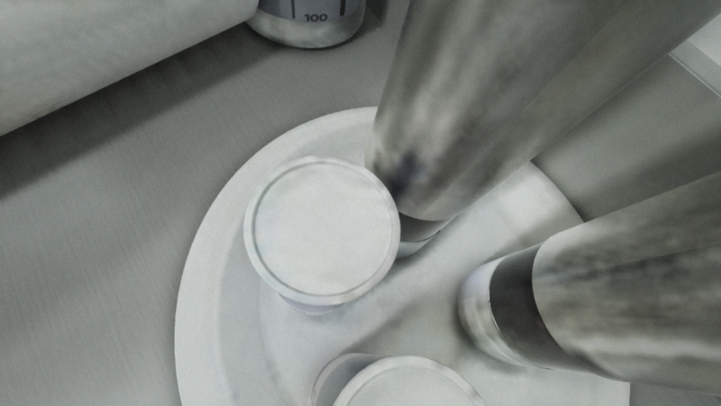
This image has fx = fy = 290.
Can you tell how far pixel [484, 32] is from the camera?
4.7 cm.
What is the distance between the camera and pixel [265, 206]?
7.7 cm.
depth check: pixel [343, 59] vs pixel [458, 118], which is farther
Pixel [343, 59].
